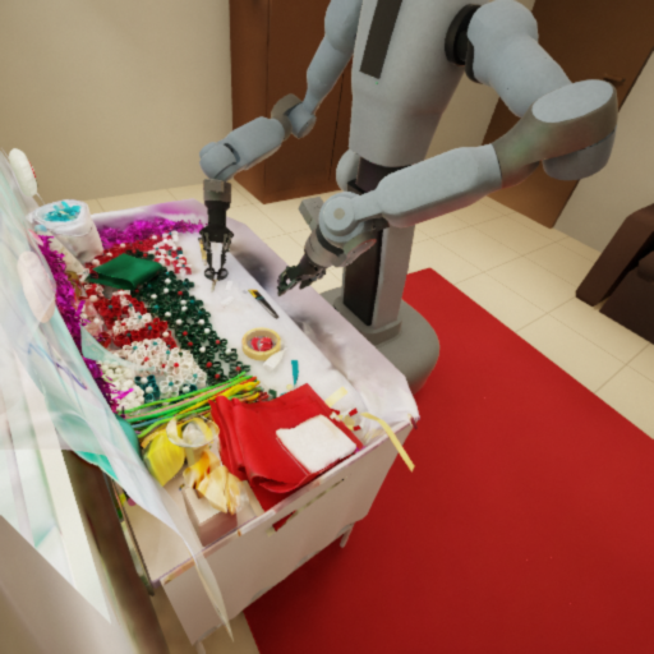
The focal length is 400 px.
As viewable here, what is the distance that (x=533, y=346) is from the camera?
2003 millimetres

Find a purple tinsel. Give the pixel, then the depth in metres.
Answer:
(132,231), 1.211 metres

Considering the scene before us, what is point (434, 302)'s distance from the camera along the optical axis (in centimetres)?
217.6

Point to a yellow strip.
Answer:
(403,455)

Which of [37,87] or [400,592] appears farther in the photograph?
[37,87]

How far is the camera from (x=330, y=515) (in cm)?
83.3

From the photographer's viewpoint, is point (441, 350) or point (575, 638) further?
point (441, 350)

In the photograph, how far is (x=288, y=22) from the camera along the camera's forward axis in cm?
213.4

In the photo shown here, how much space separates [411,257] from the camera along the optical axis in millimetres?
2514

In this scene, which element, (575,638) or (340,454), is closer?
(340,454)

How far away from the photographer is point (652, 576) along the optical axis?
1.24 meters

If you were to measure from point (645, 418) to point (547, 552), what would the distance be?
92.2 cm

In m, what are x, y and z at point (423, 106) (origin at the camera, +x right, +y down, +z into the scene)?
(0.220, -0.504, 0.903)

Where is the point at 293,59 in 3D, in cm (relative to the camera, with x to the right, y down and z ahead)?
(-19.4, -153.7, 227.0)

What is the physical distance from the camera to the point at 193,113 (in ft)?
8.44

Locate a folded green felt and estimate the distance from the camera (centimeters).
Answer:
(129, 266), 105.4 centimeters

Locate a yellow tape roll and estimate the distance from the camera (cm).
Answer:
(273, 334), 96.3 cm

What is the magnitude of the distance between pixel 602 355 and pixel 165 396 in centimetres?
214.2

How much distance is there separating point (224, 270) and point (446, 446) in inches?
40.71

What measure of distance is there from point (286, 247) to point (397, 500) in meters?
1.60

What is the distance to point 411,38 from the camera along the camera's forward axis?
2.659ft
